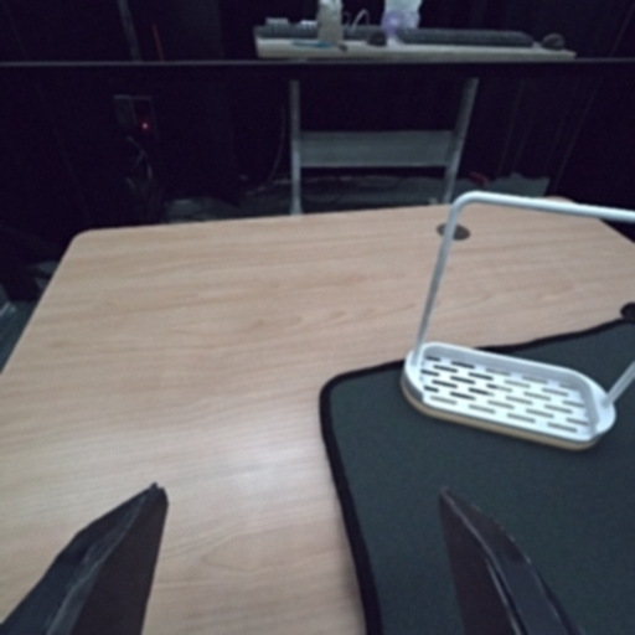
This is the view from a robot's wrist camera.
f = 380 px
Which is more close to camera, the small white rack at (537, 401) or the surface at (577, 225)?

small white rack at (537, 401)

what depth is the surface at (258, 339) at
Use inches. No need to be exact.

16

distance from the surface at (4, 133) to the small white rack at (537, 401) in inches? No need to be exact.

67

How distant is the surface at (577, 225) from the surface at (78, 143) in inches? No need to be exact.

60

